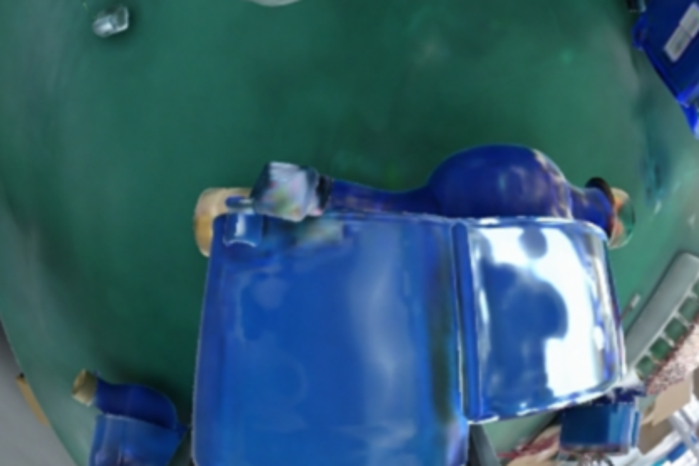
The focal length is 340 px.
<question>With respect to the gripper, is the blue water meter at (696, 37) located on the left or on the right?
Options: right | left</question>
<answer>right</answer>
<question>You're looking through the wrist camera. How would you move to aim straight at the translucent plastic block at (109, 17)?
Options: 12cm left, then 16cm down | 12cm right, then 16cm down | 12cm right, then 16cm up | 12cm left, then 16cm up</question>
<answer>12cm left, then 16cm up</answer>
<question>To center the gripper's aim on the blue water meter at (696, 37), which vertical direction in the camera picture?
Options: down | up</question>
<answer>up</answer>
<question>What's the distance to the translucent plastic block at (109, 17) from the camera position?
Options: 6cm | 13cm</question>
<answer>13cm</answer>
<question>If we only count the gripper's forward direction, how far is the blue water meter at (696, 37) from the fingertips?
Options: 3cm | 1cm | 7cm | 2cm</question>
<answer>7cm</answer>
